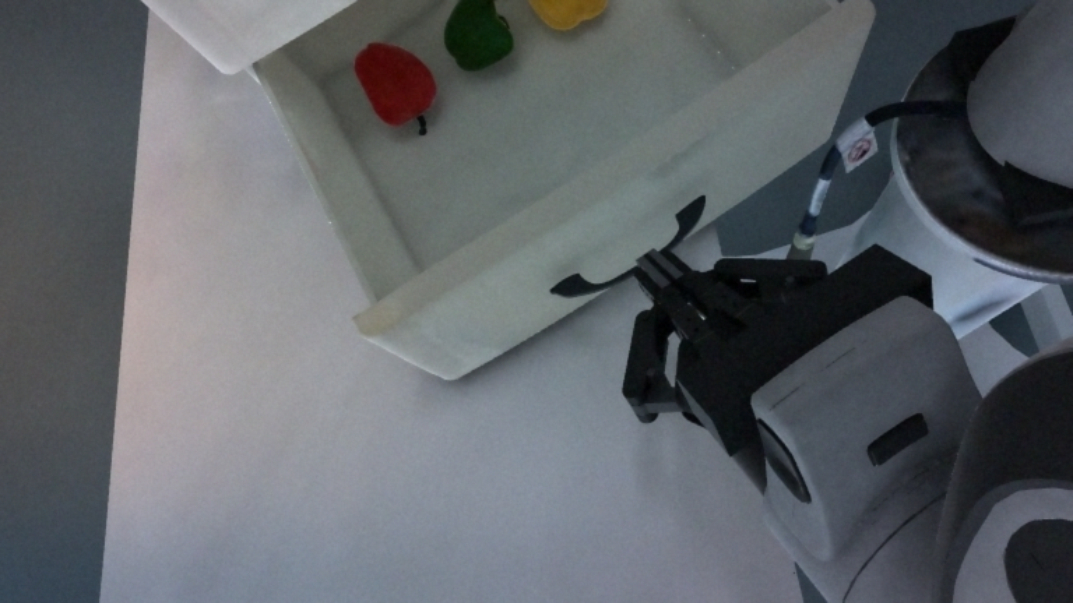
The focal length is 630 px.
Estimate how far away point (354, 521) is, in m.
0.543
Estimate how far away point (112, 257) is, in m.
1.666
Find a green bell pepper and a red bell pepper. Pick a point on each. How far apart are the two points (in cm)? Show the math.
Green bell pepper: at (481, 36), depth ~ 57.6 cm
Red bell pepper: at (389, 66), depth ~ 57.9 cm
Difference across the image ~ 8.8 cm
Depth difference = 57.9 - 57.6 = 0.3 cm
Distance = sqrt(difference across the image**2 + depth difference**2) = sqrt(8.8**2 + 0.3**2) = 8.8 cm
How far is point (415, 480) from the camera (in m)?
0.541
